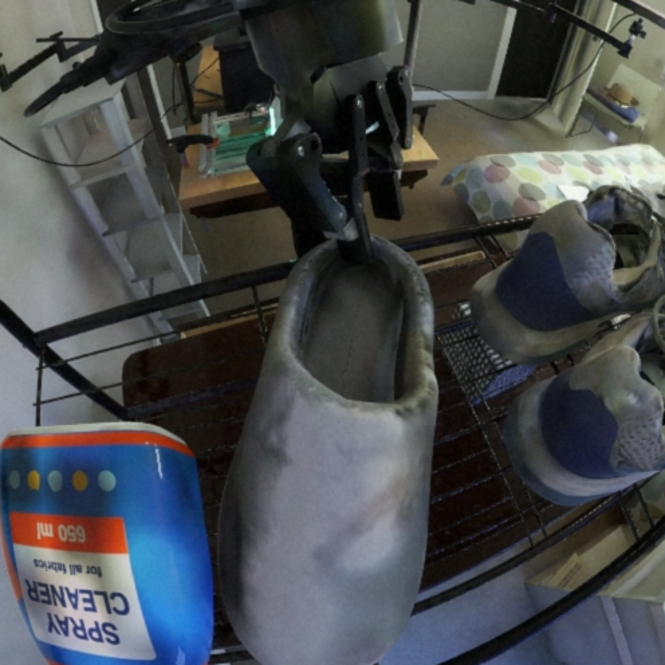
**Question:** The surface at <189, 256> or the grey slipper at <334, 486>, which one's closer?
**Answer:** The grey slipper at <334, 486>

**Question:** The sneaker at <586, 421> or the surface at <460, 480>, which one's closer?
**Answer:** The sneaker at <586, 421>

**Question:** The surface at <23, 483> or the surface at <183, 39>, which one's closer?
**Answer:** The surface at <23, 483>

